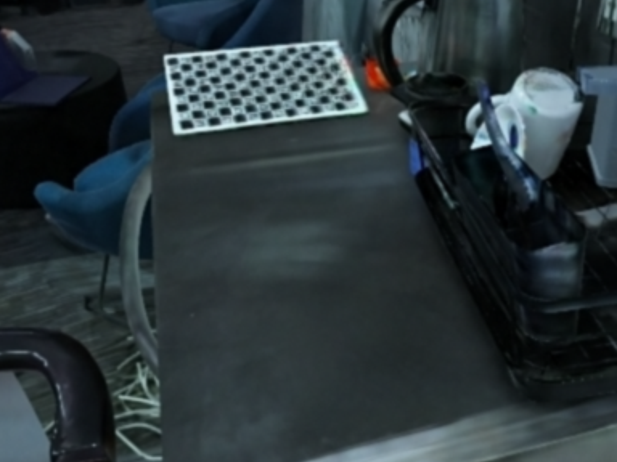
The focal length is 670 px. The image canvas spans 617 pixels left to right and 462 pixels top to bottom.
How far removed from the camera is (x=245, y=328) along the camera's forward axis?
64.0 centimetres

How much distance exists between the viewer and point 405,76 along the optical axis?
3.879 ft

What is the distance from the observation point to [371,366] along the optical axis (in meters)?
0.579

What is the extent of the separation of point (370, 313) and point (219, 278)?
6.75 inches

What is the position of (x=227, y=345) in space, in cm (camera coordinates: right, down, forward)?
(-7.3, 10.6, 62.1)

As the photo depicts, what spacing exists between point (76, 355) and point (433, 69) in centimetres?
60.3

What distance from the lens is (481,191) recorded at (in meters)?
0.609

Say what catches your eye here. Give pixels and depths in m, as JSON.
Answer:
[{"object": "black dish rack", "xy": [471, 218], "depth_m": 0.545}, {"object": "silver electric kettle", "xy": [486, 13], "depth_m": 0.848}]

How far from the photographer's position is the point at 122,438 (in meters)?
1.658

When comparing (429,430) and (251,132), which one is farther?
(251,132)

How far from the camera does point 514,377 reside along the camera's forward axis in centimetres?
51.6

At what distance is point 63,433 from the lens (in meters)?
0.505

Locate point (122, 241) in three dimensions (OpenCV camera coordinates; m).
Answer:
(-0.249, 0.016, 0.945)

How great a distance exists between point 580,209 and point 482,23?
277 mm

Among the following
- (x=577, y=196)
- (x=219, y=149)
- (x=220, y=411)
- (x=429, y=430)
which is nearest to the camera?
(x=429, y=430)

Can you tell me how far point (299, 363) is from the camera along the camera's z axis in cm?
59.1

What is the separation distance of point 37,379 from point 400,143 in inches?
53.95

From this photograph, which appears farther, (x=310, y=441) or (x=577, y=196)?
(x=577, y=196)
